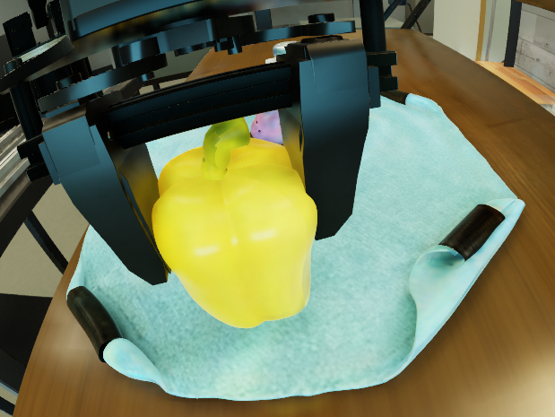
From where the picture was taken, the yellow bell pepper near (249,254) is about 8cm away.
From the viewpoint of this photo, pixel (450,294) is 12cm away.
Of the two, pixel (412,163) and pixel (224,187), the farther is pixel (412,163).
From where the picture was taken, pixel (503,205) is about 15cm away.
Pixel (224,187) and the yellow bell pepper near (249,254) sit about 2cm from each other.
